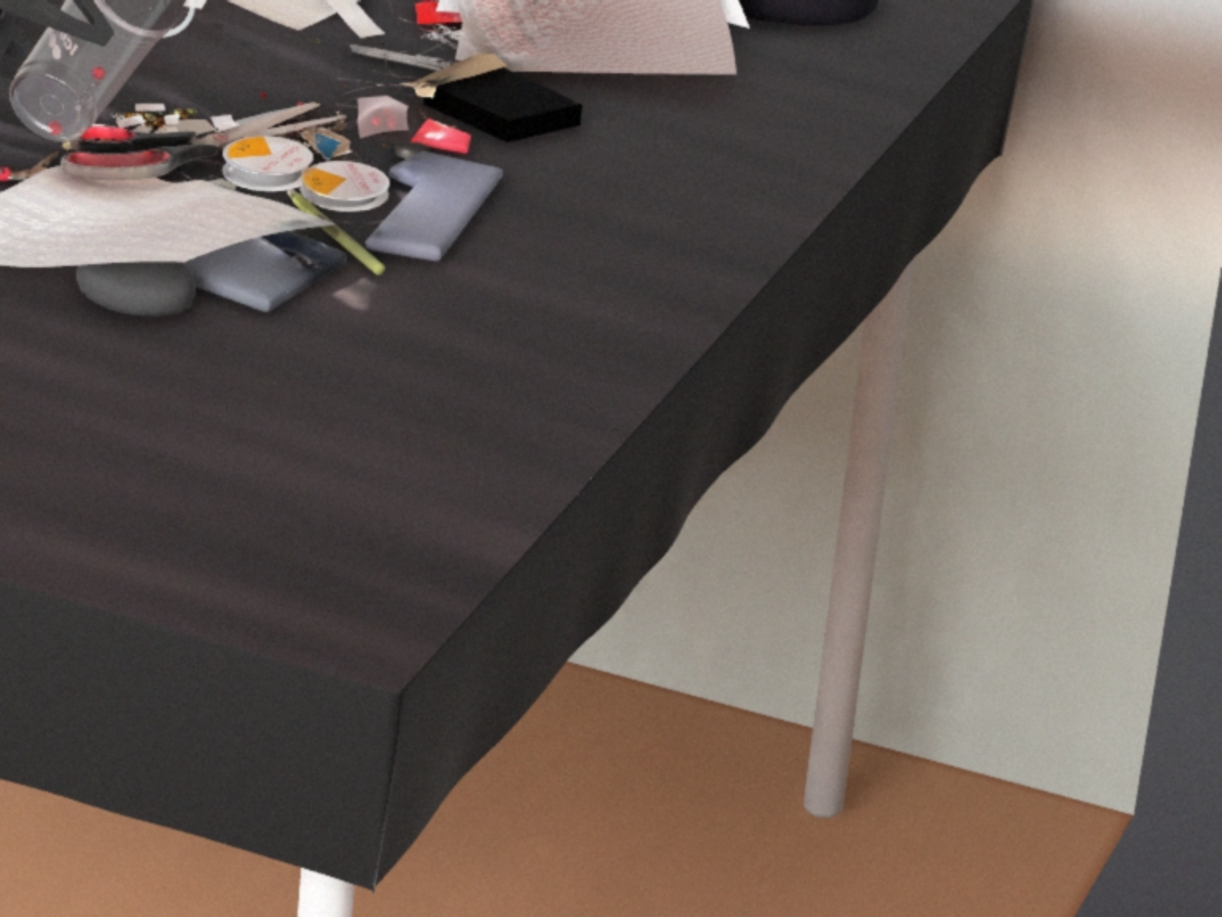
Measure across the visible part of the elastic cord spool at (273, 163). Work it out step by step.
Actual size ≈ 6.0 cm
Edges: (225, 163), (310, 163)
Apparent size = 310 - 225 = 85 px
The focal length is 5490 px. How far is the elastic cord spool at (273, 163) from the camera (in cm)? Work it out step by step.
Depth = focal length · actual size / apparent size = 5490 · 6.0 / 85 = 387.5 cm
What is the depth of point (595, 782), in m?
4.651
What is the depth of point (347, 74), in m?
4.097
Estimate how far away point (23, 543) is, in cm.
343.5
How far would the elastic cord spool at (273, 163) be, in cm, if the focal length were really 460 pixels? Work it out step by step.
Depth = focal length · actual size / apparent size = 460 · 6.0 / 85 = 32.5 cm
